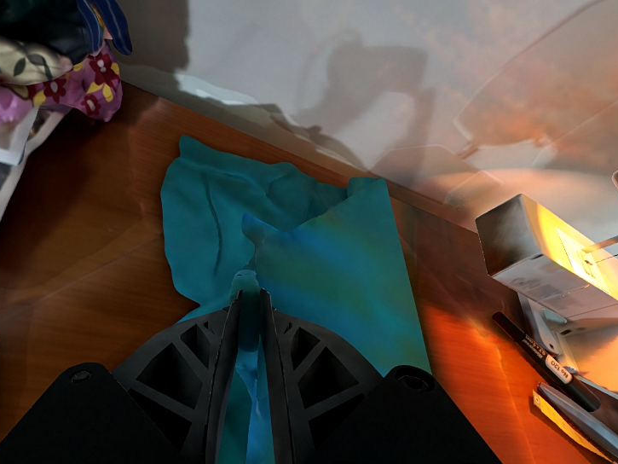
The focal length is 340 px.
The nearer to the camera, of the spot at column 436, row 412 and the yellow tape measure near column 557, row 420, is the spot at column 436, row 412.
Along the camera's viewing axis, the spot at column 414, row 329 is 18.6 cm out.
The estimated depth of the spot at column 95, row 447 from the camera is 3.8 cm.
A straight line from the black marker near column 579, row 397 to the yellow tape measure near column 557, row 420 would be 5.0 cm long.
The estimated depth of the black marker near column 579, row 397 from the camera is 42.4 cm.
